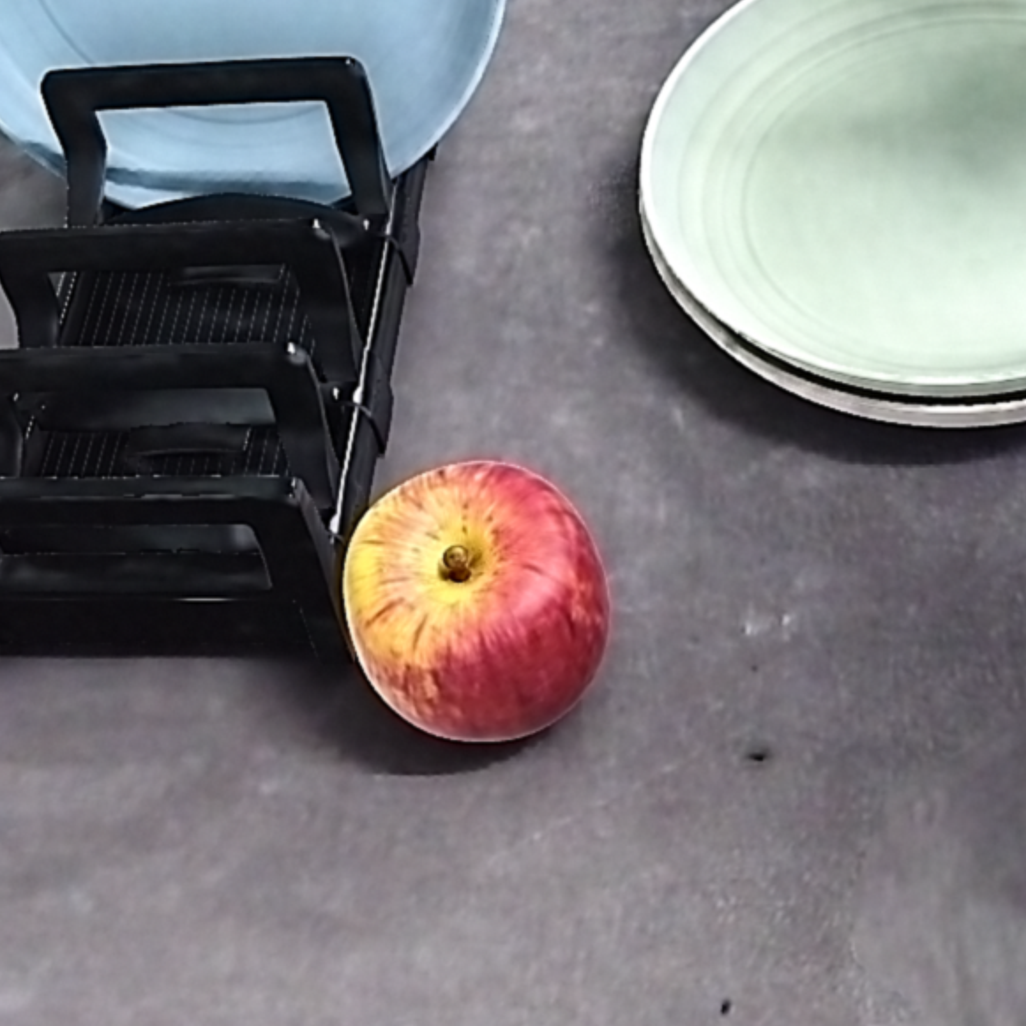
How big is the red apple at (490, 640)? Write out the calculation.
Physical size ~ 7.4 cm
Edge pixels: (433, 470), (522, 736)
Apparent size = sqrt((522 - 433)**2 + (736 - 470)**2) = 280 px
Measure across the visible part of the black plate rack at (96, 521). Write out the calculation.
Physical size ~ 18.3 cm
Edge pixels: (106, 644), (199, 62)
Apparent size = sqrt((199 - 106)**2 + (644 - 62)**2) = 589 px
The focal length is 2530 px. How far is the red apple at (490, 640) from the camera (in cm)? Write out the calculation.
Distance = focal length * physical size / apparent size = 2530 * 7.4 / 280 = 66.9 cm
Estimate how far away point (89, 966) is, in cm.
66.4
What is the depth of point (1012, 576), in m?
0.703
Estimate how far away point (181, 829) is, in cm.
68.9
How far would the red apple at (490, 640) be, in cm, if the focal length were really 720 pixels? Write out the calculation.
Distance = focal length * physical size / apparent size = 720 * 7.4 / 280 = 19.0 cm
